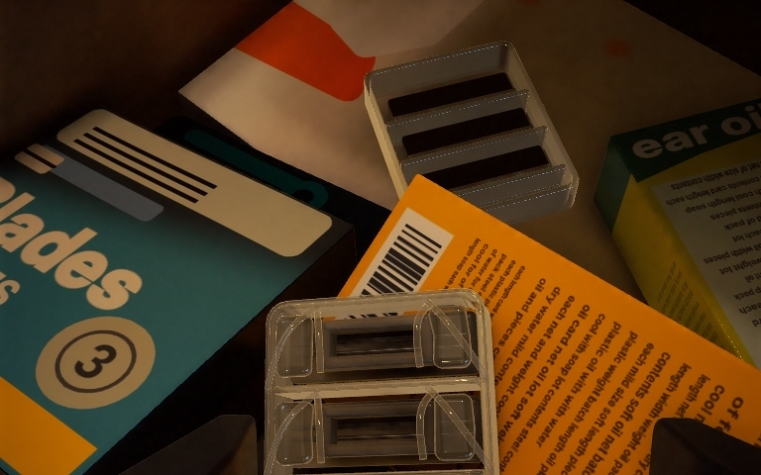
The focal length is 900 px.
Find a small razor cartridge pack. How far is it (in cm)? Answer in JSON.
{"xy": [444, 139], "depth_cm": 23.3}
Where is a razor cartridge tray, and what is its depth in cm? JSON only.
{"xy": [445, 436], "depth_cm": 14.4}
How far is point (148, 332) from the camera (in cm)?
17.4
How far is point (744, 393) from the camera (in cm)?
13.8
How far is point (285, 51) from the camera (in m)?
0.26
